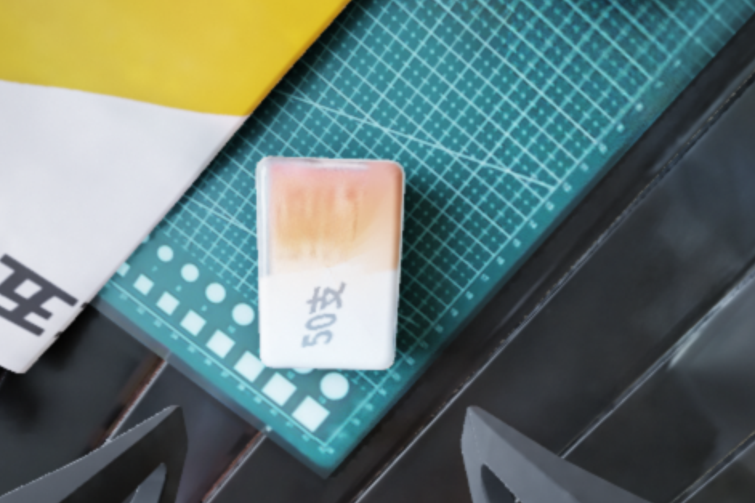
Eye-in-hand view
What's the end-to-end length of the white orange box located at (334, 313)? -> 8 cm.
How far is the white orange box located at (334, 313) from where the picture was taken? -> 16 cm.
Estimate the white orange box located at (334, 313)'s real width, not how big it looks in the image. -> 5 cm.
